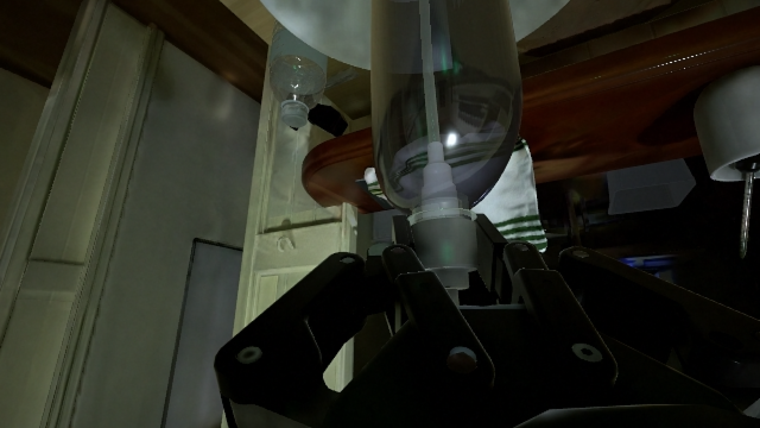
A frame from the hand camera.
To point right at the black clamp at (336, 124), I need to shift 91 mm to the left and 8 mm up.
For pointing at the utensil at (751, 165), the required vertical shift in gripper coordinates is down.
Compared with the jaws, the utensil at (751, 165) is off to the right.
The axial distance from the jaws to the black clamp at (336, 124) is 407 mm.
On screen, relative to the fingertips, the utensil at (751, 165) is higher.
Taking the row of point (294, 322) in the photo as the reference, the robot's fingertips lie above it.
